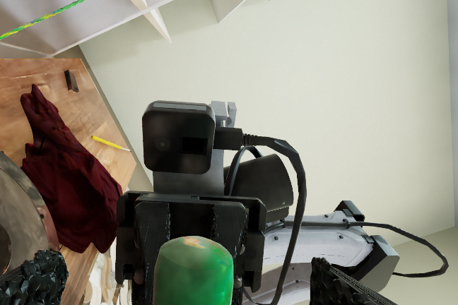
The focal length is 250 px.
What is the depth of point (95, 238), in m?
0.43
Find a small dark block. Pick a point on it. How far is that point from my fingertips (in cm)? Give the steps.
Where the fingertips would meet: at (185, 269), depth ~ 9.5 cm
Small dark block: at (72, 87), depth ~ 54.9 cm
Ahead = object depth - fingertip depth = 54.9 - 9.5 = 45.4 cm
Right of the fingertips ~ -25.4 cm
Down from the fingertips ~ -18.3 cm
Straight-line distance = sqrt(ahead**2 + right**2 + down**2) = sqrt(45.4**2 + (-25.4)**2 + (-18.3)**2) = 55.1 cm
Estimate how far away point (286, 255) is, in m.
0.22
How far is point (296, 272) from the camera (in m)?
0.40
